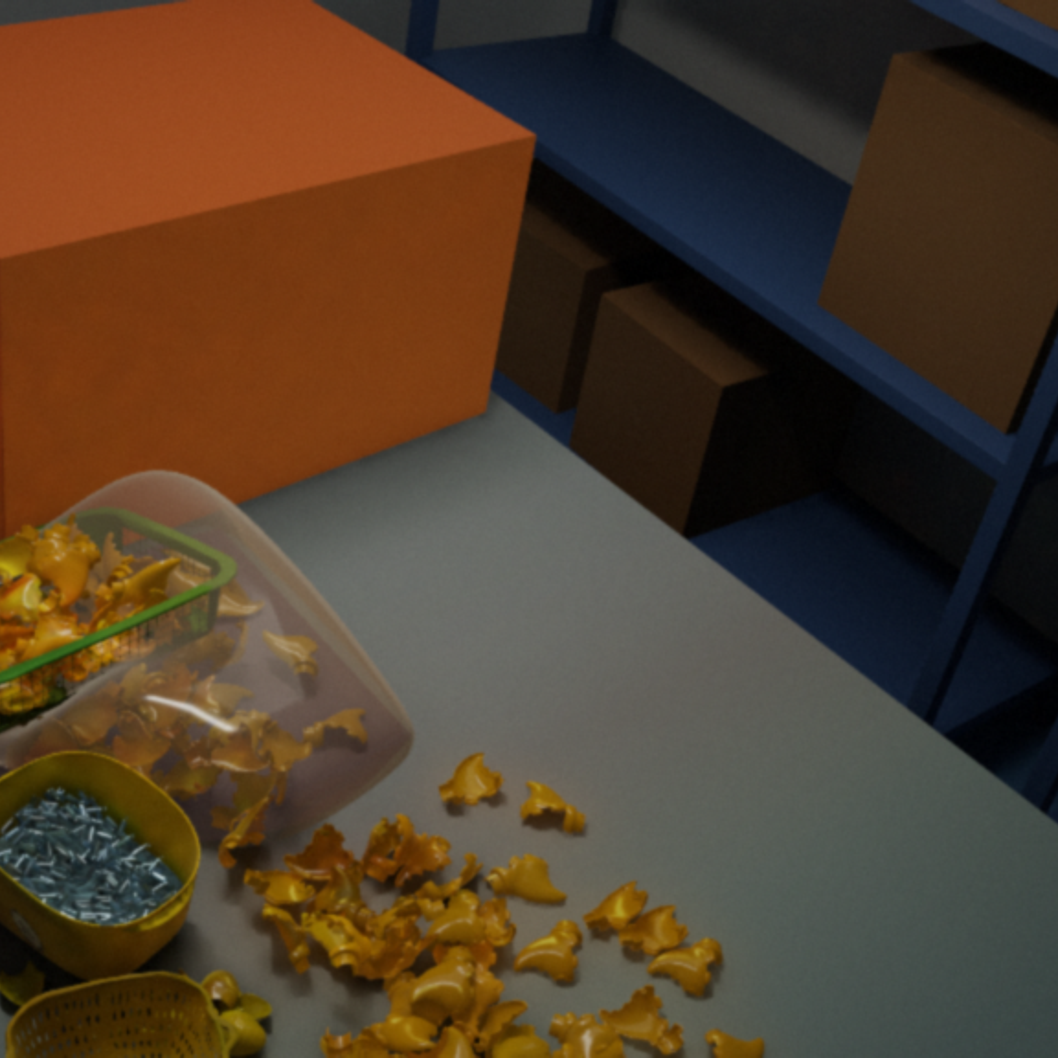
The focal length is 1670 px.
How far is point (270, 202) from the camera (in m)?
1.840
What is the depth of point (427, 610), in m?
1.980
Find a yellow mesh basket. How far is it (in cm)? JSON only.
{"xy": [221, 1049], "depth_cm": 136.6}
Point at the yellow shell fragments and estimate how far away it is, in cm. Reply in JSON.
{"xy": [26, 566], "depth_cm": 174.6}
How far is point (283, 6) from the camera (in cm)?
228.3
